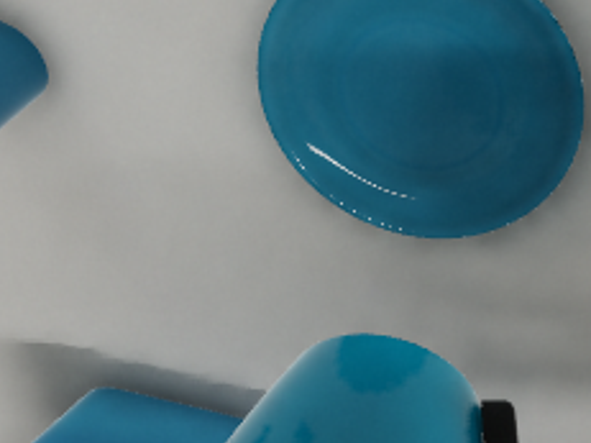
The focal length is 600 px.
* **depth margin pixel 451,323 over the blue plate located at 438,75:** 7cm.
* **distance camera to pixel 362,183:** 21cm.
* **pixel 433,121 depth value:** 18cm.
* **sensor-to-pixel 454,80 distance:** 17cm.
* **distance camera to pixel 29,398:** 39cm.
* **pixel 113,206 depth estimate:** 26cm.
